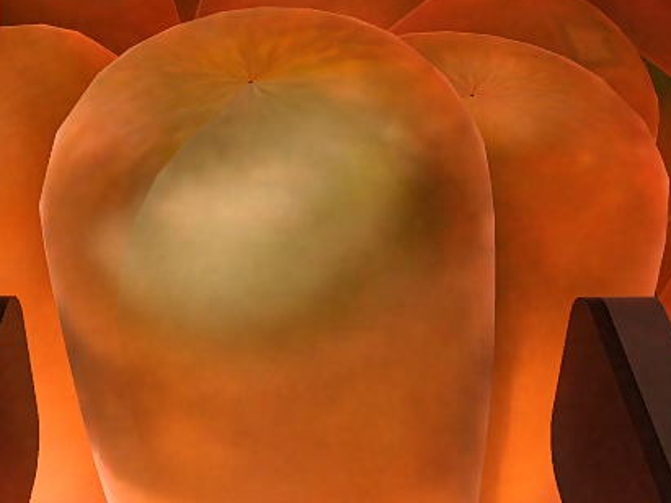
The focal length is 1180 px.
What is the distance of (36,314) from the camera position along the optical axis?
128 millimetres

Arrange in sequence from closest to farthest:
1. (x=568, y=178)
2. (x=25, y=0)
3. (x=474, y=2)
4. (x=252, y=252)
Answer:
(x=252, y=252) < (x=568, y=178) < (x=474, y=2) < (x=25, y=0)

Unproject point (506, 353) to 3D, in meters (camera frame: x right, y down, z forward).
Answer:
(0.017, 0.010, 0.121)

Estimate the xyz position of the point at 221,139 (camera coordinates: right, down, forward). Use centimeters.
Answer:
(-0.9, -0.9, 9.1)

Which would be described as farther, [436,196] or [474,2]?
[474,2]

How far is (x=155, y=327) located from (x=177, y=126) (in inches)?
0.63

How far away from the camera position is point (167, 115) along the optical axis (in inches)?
3.68

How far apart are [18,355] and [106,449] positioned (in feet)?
0.040

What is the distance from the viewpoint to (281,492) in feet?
0.333

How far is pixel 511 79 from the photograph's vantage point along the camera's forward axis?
0.421 ft

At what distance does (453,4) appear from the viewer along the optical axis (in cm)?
15.7

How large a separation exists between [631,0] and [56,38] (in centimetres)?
7.7

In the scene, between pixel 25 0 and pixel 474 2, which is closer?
pixel 474 2

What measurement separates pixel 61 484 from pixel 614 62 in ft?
0.307

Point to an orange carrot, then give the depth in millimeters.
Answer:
[319,209], 87 millimeters

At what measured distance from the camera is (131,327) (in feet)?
0.302

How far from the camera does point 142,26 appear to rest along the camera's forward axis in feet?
0.603

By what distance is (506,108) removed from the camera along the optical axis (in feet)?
0.408
